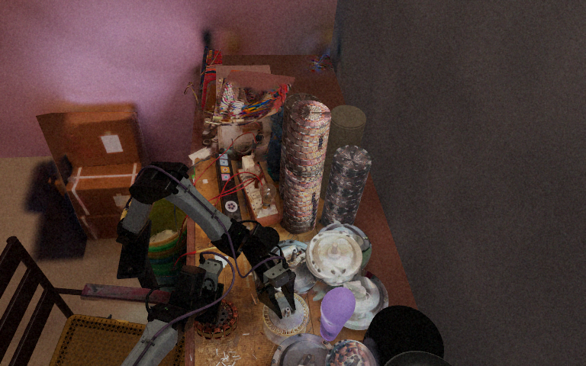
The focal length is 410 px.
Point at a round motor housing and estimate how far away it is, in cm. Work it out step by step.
Location: (322, 254)
Endpoints: (305, 258), (362, 258)
Span in pixels = 362 - 305 = 57 px
True span ~ 16.9 cm
Depth = focal length * true span / span in pixels = 410 * 16.9 / 57 = 121.6 cm
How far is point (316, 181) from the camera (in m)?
1.22
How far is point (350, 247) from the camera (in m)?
1.21
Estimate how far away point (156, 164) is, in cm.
101.7
